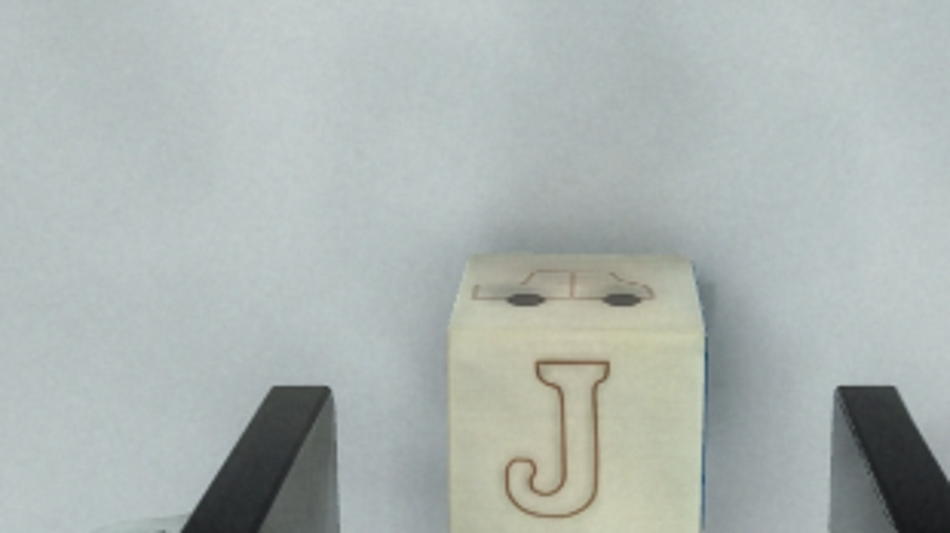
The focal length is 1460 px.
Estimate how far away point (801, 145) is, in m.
0.19
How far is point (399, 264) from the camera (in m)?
0.20
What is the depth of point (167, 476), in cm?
20.1
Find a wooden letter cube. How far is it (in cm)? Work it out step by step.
Pixel: (602, 335)
Endpoints: (447, 410), (704, 410)
Apparent size = 704 - 447 = 257 px
Physical size ≈ 2.9 cm
Depth = focal length * physical size / apparent size = 1460 * 2.9 / 257 = 16.5 cm
